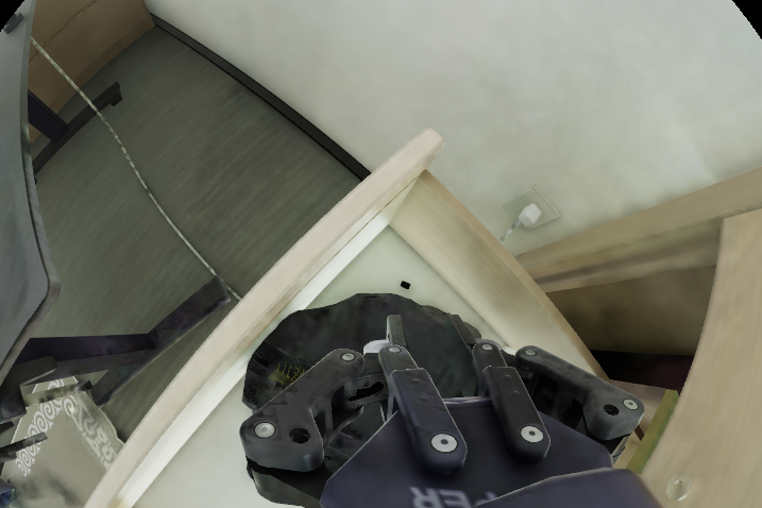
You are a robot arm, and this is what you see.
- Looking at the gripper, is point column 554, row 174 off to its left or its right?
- Right.
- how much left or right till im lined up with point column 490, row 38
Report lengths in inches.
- Right by 5.2 inches.
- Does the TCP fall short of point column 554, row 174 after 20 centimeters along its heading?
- Yes.
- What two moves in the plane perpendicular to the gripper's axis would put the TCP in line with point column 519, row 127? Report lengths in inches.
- Right by 7.9 inches; up by 6.9 inches.
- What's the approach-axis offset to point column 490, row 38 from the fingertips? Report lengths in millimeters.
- 247 millimeters.
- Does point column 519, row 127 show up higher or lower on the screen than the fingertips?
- Higher.
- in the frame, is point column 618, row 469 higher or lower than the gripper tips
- Lower.
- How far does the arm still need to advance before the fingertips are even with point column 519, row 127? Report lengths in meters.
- 0.309 meters.
